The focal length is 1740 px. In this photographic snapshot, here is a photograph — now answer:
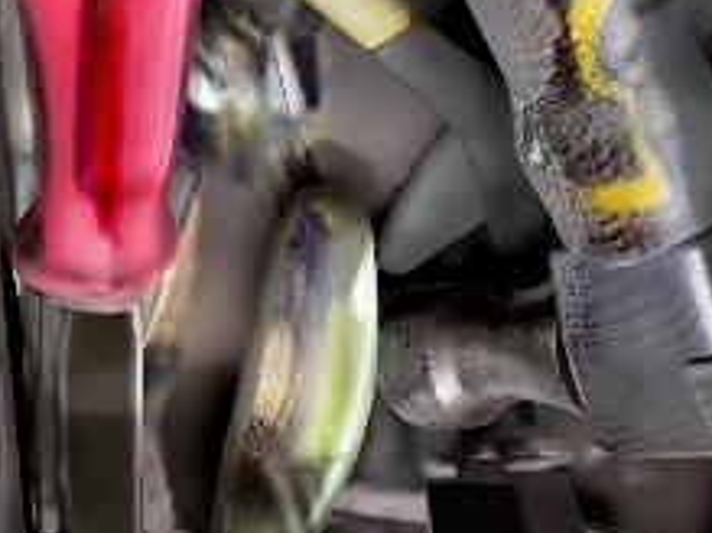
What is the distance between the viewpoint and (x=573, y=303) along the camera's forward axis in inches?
10.20

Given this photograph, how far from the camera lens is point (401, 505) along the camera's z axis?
0.32 meters

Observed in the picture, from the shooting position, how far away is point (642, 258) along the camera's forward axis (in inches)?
9.75

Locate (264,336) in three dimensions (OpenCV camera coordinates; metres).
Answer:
(-0.015, 0.011, 0.279)

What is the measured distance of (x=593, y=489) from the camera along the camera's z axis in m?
0.32

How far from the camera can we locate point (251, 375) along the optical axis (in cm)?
28.3

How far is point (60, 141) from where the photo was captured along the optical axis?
0.25 m

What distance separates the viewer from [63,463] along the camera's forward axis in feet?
0.98

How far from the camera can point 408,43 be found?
0.26 metres

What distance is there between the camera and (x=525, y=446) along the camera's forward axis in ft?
1.01
